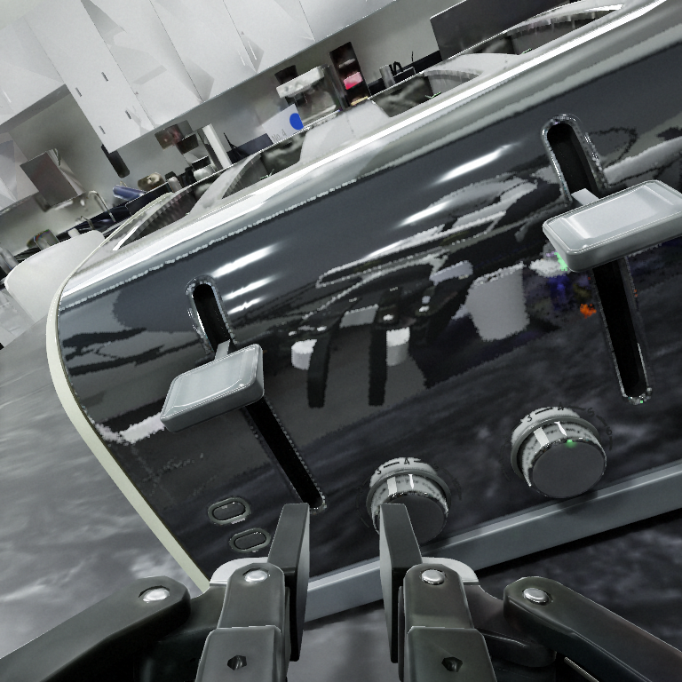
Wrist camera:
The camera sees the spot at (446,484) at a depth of 7.6in.
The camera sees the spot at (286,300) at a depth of 6.6in.
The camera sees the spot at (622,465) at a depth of 7.5in.
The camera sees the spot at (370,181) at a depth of 6.5in.
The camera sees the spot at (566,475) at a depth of 7.1in.
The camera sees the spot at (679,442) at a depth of 7.3in.
